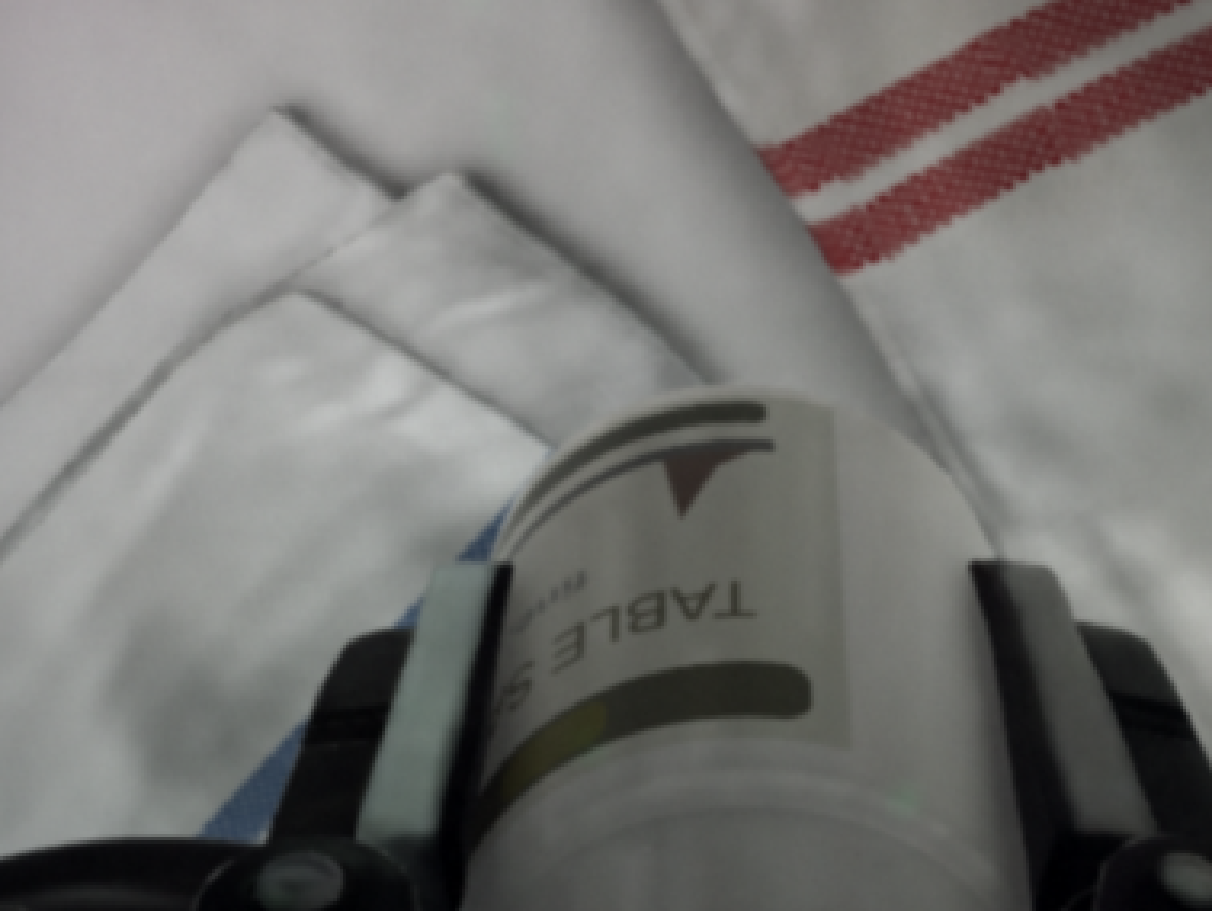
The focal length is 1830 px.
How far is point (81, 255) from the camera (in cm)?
30.7
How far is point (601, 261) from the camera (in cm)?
30.9
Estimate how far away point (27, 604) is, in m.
0.324
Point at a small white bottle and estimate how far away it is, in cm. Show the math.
Position in the image: (707, 572)
Edges: (500, 652), (993, 652)
Apparent size = 993 - 500 = 493 px
True size: about 3.6 cm
Depth = focal length * true size / apparent size = 1830 * 3.6 / 493 = 13.4 cm
